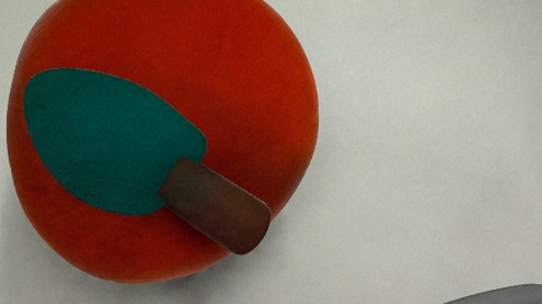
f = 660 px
### Which is the far one, point (244, 195) or point (435, 285)?
A) point (244, 195) B) point (435, 285)
B

### Find which of point (31, 281) and point (183, 122) lies farther from the camera.
A) point (31, 281) B) point (183, 122)
A

### Is the red plush toy near (113, 144) more in the foreground than point (274, 145)?
A) Yes B) No
A

### How much is the distance from point (83, 254) to point (274, 145)?
A) 0.025 m B) 0.049 m
B

### From the viewpoint of this shot, is point (83, 254) under 0.061 m away?
A) Yes B) No
B

